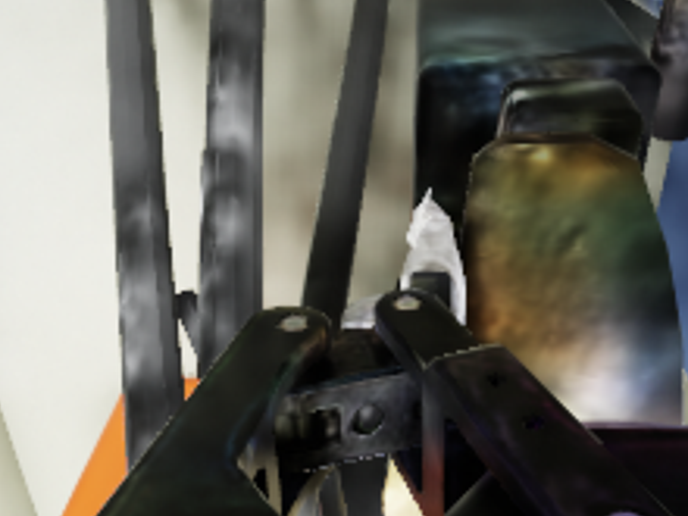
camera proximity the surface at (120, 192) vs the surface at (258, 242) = the surface at (258, 242)
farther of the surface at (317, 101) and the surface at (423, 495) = the surface at (317, 101)
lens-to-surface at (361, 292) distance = 12.4 inches
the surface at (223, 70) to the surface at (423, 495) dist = 3.5 inches
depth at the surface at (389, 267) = 12.0 inches
